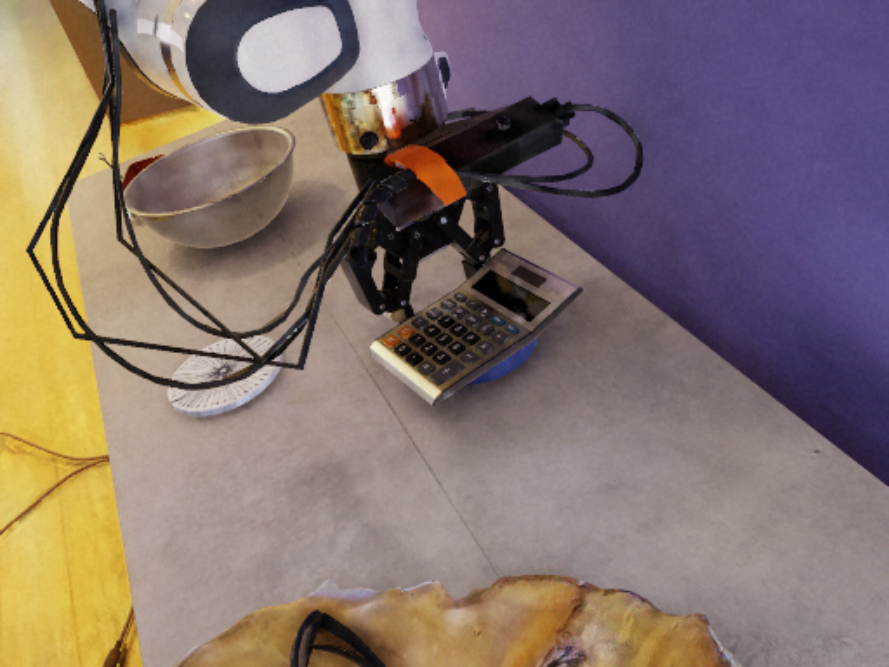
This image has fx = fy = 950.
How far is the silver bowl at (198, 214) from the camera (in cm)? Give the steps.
Physical span ≈ 16.9 cm
Opposite edges: (139, 216), (293, 165)
Span in the image = √((293 − 139)² + (216 − 165)²) = 162 px
Distance from the camera = focal length × physical span / span in the image = 950 × 16.9 / 162 = 99.1 cm
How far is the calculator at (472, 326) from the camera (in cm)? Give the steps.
Physical span ≈ 14.5 cm
Opposite edges: (399, 379), (549, 271)
Span in the image = √((549 − 399)² + (379 − 271)²) = 185 px
Distance from the camera = focal length × physical span / span in the image = 950 × 14.5 / 185 = 74.5 cm
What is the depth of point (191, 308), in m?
0.96
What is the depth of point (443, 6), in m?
0.96
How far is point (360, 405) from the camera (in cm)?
75.4
